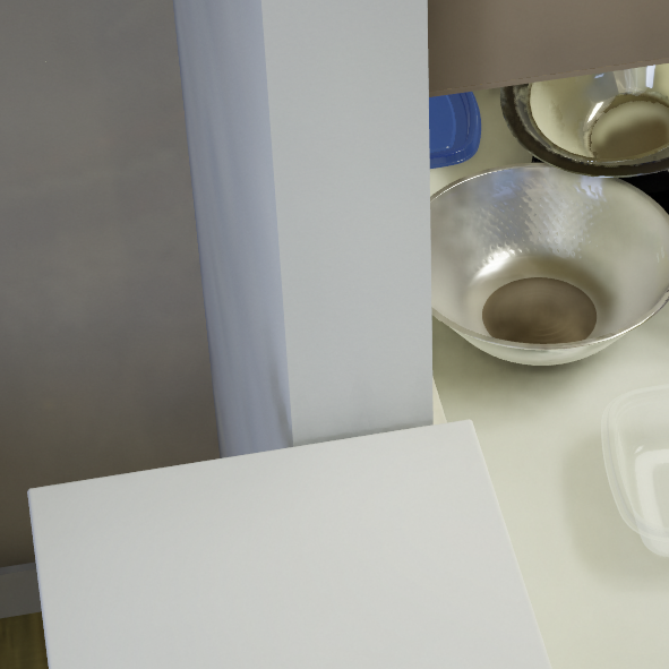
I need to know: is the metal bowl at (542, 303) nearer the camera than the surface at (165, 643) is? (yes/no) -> no
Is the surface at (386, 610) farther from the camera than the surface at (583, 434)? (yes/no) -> no
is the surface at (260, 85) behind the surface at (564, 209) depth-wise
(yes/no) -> no
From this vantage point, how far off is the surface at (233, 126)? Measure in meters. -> around 2.00m
